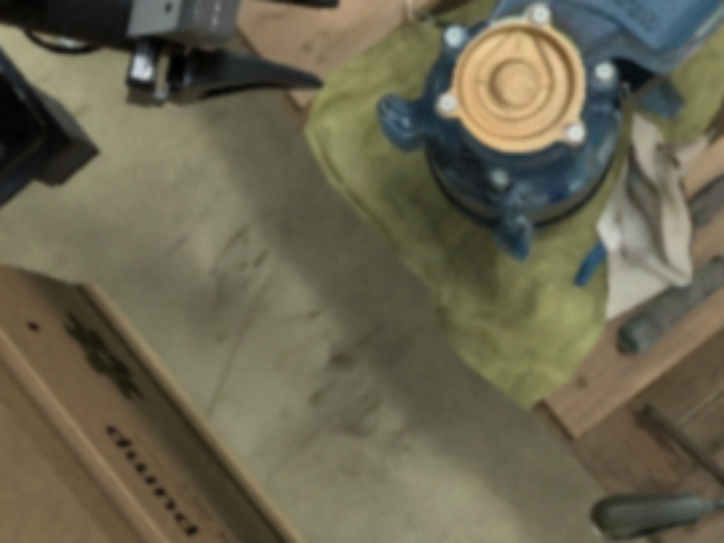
distance camera the ratchet wrench @ (717, 268)
Give it in inches. No need to be exact. Format: JSON

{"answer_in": 37}

How far does the camera sit from the tan cover plate @ (514, 68)? Give it in inches. No need to be exact. Format: JSON

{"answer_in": 31}

How long would a straight line from the ratchet wrench @ (717, 268) to the tan cover plate @ (514, 68) be? Give it in inches. No need to be exact. Format: JSON

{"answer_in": 9}

What's the spatial distance between the spot at (450, 330) and the spot at (137, 541)? Give it in inches. No need to be exact. Format: JSON

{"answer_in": 10}

The spot at (137, 541) and the spot at (223, 81): which is further from the camera? Format: JSON

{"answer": "spot at (137, 541)"}

Is the spot at (391, 156) less than 26 inches from the camera? Format: JSON

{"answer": false}

